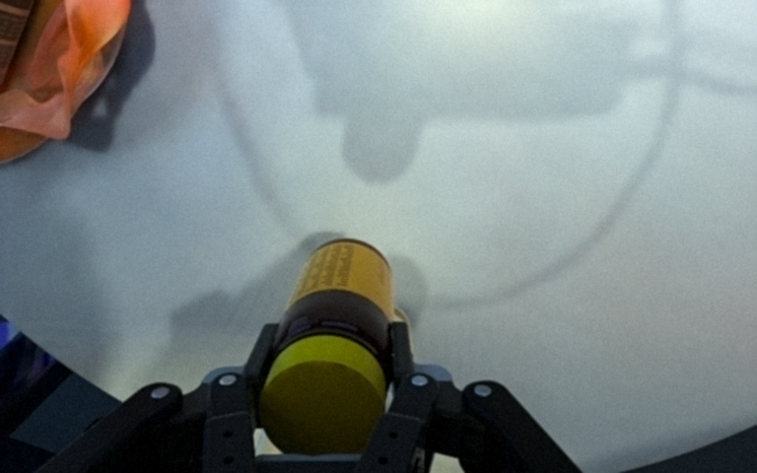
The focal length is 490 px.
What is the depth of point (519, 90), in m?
0.322
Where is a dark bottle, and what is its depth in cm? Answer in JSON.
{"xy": [330, 278], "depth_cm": 19.5}
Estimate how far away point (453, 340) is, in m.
0.383
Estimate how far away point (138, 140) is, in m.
0.336
